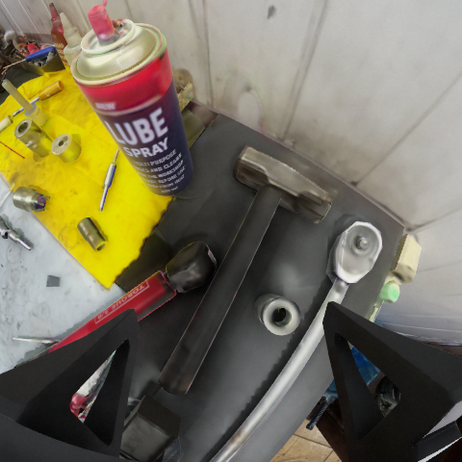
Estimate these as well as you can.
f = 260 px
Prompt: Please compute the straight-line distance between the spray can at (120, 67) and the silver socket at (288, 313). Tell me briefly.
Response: The spray can at (120, 67) and the silver socket at (288, 313) are 209 mm apart.

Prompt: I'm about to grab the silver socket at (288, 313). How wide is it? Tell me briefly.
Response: The breadth of the silver socket at (288, 313) is about 29 mm.

